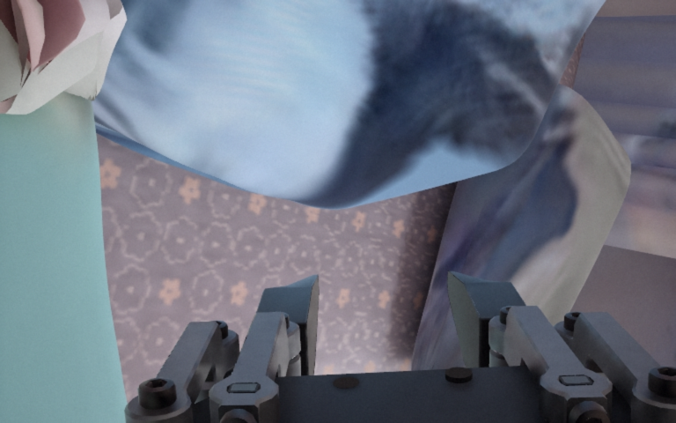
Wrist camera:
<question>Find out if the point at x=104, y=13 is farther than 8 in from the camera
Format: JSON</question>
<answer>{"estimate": true}</answer>
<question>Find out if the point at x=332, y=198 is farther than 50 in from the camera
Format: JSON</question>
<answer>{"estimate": false}</answer>
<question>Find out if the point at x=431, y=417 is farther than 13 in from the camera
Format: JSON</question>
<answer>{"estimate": false}</answer>
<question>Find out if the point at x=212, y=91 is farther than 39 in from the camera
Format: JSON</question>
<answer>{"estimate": false}</answer>
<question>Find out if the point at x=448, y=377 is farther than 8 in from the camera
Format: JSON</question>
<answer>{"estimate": false}</answer>
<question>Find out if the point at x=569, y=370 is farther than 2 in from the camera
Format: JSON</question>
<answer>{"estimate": true}</answer>
